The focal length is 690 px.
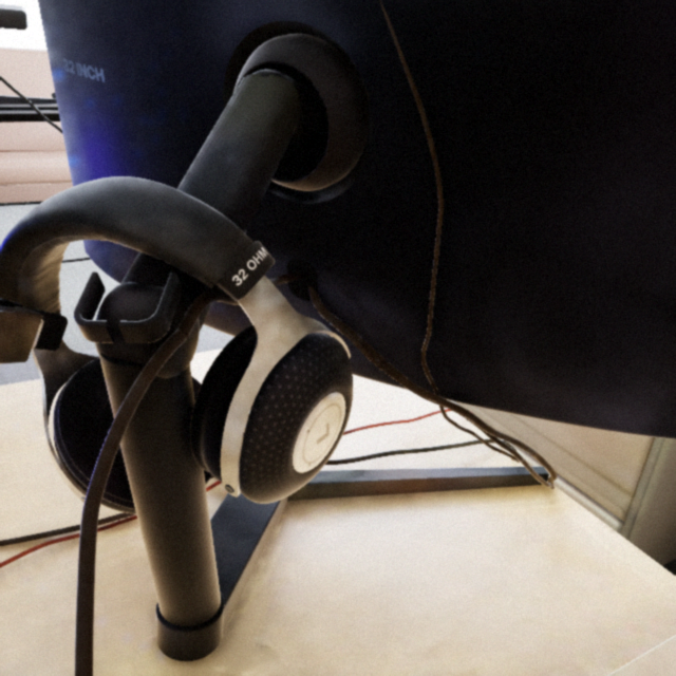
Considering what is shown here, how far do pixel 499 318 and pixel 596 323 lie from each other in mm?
65

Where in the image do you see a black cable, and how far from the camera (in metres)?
[89, 542], 0.253 metres

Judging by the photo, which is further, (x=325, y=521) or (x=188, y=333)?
(x=325, y=521)

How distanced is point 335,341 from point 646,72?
230 mm

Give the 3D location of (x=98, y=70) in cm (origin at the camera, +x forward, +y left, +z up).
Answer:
(57.4, 20.0, 22.4)

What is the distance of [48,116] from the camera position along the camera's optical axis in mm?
1003

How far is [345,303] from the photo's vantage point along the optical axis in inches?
21.13

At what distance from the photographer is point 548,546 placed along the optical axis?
1.970ft

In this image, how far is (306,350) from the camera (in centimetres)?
34.7

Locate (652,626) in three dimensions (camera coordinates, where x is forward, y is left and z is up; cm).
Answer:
(52.8, -24.2, -22.2)

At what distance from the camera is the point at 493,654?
19.30 inches

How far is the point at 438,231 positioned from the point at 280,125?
12.6 centimetres

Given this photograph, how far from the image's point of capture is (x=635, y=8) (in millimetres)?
370

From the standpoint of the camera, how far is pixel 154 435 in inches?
13.30

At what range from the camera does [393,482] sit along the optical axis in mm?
638

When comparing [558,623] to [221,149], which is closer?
[221,149]

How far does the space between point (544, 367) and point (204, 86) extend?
32.3cm

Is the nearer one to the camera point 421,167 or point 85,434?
point 85,434
